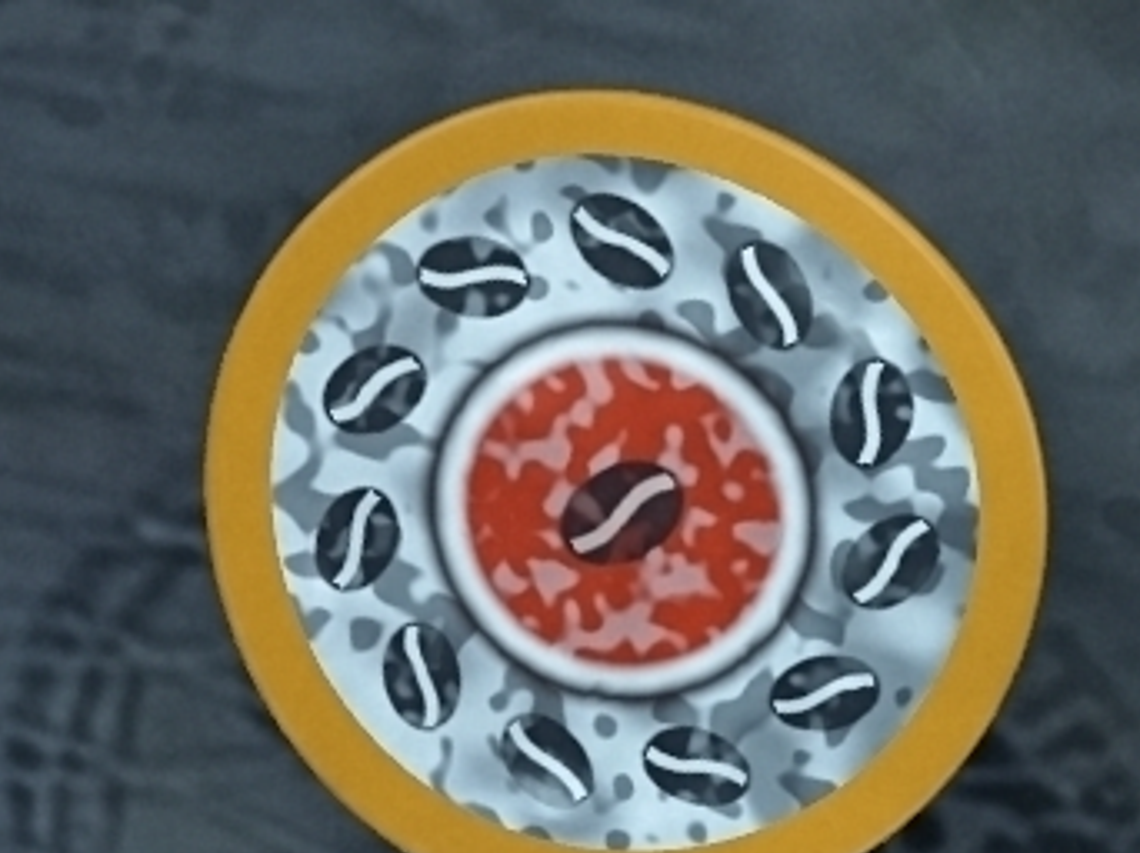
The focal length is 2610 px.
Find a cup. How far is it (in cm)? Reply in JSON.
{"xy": [795, 471], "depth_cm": 15.9}
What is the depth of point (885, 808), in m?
0.164
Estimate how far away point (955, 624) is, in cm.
16.2
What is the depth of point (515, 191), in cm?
15.6
